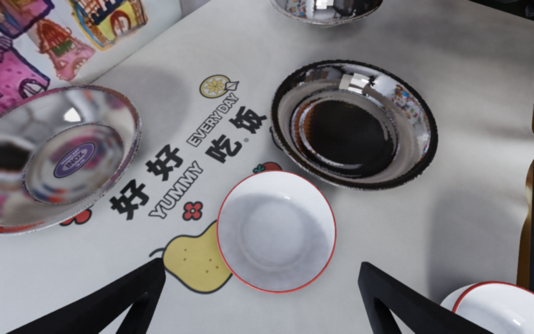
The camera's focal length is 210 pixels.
Lateral shift needed to align the end effector with the silver steel plate at 74,172?
7.1 in to the left, approximately.
Compute the distance along the gripper's forward axis from the finger tips to the silver steel plate at 74,172.
That'd be 4.1 in.
Would you say the end effector should go up or down, in its camera view, to point directly at the silver steel plate at 74,172?
Up, toward the silver steel plate at 74,172.
From the jaws, how far left or right is the white bowl at 281,217?
From here, 0.6 in to the right.
How far in front of the end effector tip, along its axis, is the point at 47,177?
Something like 3.9 in.
need to line up on the point at 285,84, how much each way
Jog 0.9 in to the right and 3.7 in up.
Does the hand's line of travel pass the point at 281,257 at a distance of 1 in or less?
no
In the wrist image, what vertical offset does the point at 47,177 have from the end effector's pointing axis?
0.4 in up in the wrist view.
